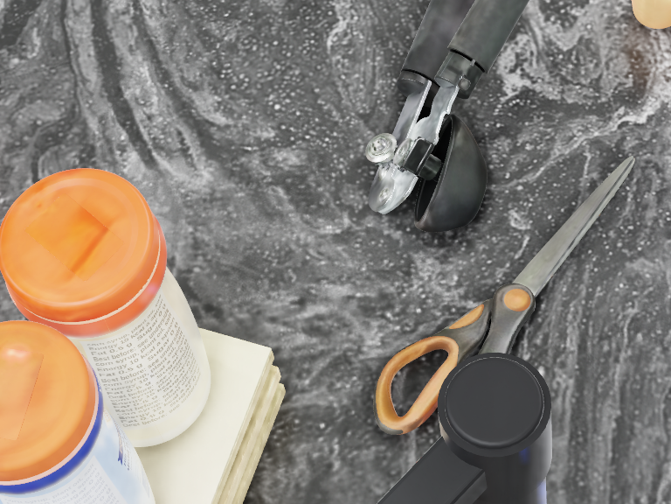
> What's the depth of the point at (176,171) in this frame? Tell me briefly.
From the viewpoint of this photo, the point at (176,171) is 117.1 cm away.
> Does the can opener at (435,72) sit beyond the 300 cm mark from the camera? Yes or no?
no
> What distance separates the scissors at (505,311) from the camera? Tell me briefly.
Measured from the camera, the scissors at (505,311) is 109.3 cm away.
